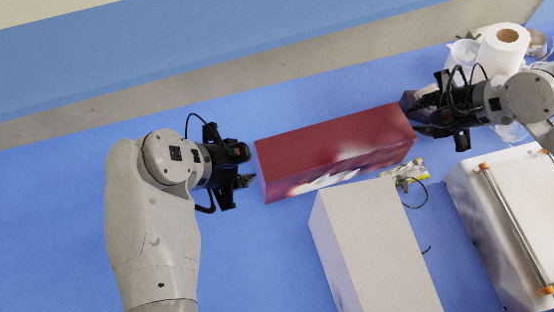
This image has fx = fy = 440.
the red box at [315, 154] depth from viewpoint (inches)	32
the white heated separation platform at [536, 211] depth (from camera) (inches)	31
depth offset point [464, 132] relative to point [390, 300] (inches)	6
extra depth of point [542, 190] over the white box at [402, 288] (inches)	6
